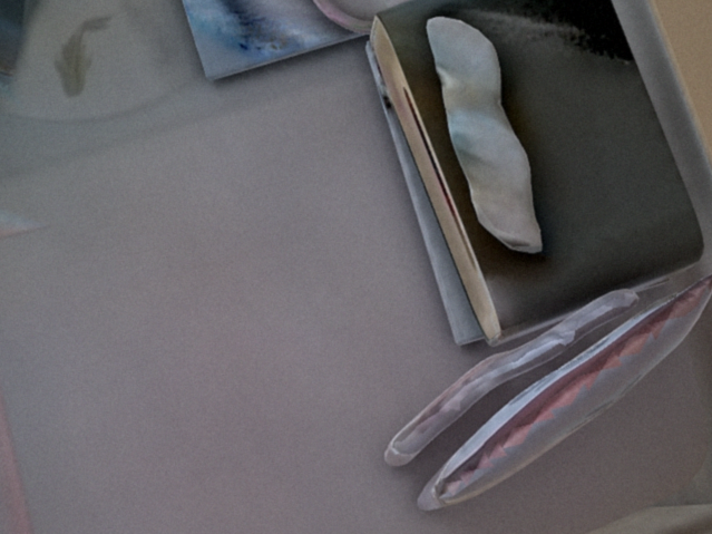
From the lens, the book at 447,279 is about 5.4 ft away.
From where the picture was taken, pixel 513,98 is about 5.0 ft away.
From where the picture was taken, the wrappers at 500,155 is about 4.9 ft away.
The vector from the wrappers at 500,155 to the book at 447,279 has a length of 0.5 ft.
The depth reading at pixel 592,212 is 5.0 ft.
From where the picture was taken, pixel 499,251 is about 5.0 ft away.
